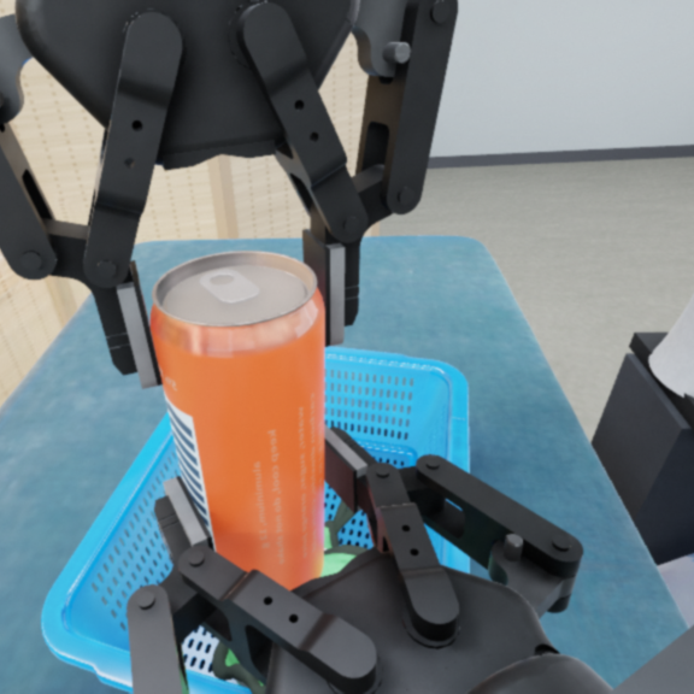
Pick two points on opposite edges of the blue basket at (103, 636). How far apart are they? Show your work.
Real size ~ 20.7 cm
Opposite edges: (81, 668), (162, 419)
Size in the image = sqrt((162 - 81)**2 + (668 - 419)**2) = 262 px
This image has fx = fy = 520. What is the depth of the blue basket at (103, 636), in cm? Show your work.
Distance = focal length * real size / size in the image = 520 * 20.7 / 262 = 41.1 cm
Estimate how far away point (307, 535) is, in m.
0.20
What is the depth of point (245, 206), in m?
1.47
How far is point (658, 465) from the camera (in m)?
0.62
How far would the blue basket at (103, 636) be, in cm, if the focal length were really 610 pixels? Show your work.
Distance = focal length * real size / size in the image = 610 * 20.7 / 262 = 48.2 cm
